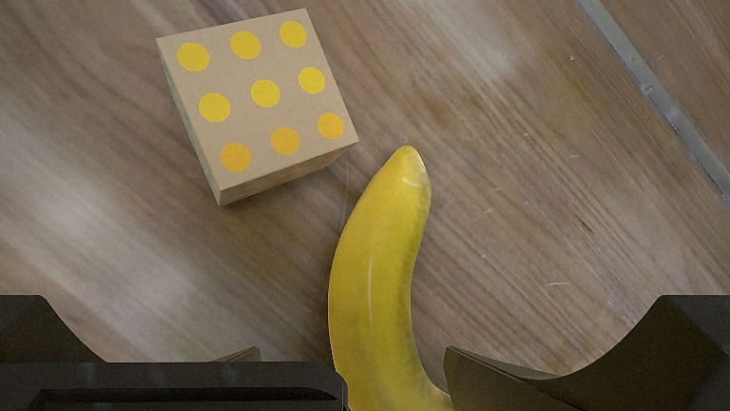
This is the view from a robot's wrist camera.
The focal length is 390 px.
width of the patterned cube at pixel (x=292, y=124)	5.9 cm
more remote of the patterned cube at pixel (x=292, y=124) and the toy banana at pixel (x=369, y=303)	The toy banana
